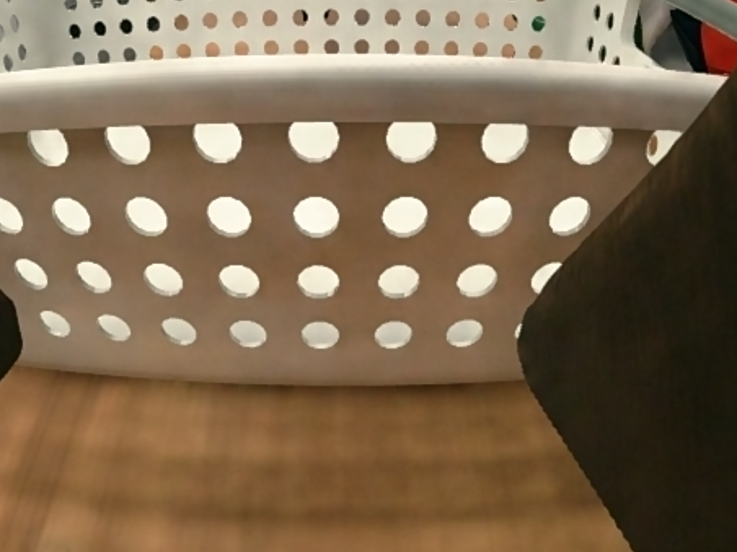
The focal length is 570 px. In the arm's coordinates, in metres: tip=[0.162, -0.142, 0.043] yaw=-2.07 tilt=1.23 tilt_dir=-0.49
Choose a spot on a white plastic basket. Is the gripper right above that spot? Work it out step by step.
White plastic basket: pixel (317, 210)
Where the gripper would land: (277, 445)
Gap right in the picture ≈ 0.008 m
Gap up in the picture ≈ 0.086 m
Picture right, in the arm's axes = (cos(yaw), sin(yaw)) = (cos(-2.07), sin(-2.07)) = (-0.479, -0.878)
Picture up, in the arm's axes = (-sin(yaw), cos(yaw)) = (0.878, -0.479)
Move = gap right × picture right + gap up × picture up = 0.008 × (-0.479, -0.878) + 0.086 × (0.878, -0.479) = (0.072, -0.048) m
Goal = tip + move = (0.162, -0.142) + (0.072, -0.048) = (0.234, -0.190) m
Distance to move = √(0.072² + (-0.048)²) = 0.087 m
Lined up (within 0.02 m)? 0.087 ≥ 0.02, so no
